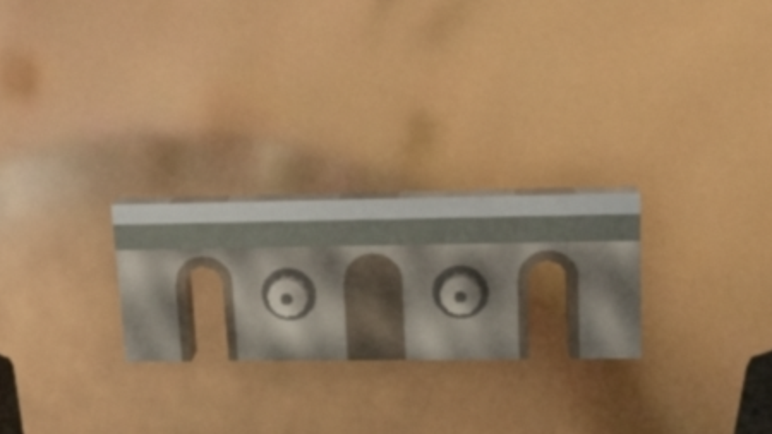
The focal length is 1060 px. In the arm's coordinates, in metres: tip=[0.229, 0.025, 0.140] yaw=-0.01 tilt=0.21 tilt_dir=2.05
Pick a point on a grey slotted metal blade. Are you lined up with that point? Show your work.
Grey slotted metal blade: at (469, 261)
Going straight down, the gripper lands at: (408, 143)
Error right in the image ≈ 0.010 m
Error up in the image ≈ -0.019 m
Image right, in the arm's axes = (cos(yaw), sin(yaw)) = (cos(-0.01), sin(-0.01)) = (1.000, -0.010)
Image up, in the arm's axes = (-sin(yaw), cos(yaw)) = (0.010, 1.000)
Move = error right × image right + error up × image up = 0.010 × (1.000, -0.010) + (-0.019) × (0.010, 1.000) = (0.010, -0.019) m
Goal = tip + move = (0.229, 0.025) + (0.010, -0.019) = (0.239, 0.006) m
Distance to move = √(0.010² + (-0.019)²) = 0.021 m
Lined up (within 0.02 m)? 0.021 ≥ 0.02, so no
